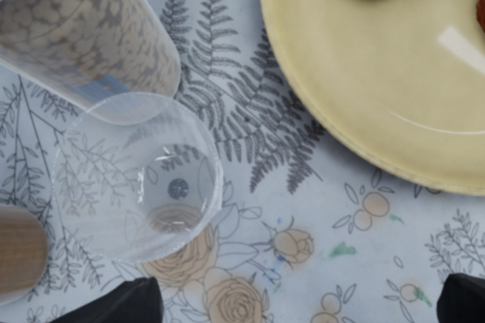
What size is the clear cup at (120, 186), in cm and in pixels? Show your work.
Actual size ≈ 6.0 cm
Endpoints: (63, 225), (207, 129)
Size in the image = √((207 − 63)² + (225 − 129)²) = 173 px
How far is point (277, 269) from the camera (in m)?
0.23
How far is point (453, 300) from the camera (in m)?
0.10
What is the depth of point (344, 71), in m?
0.23
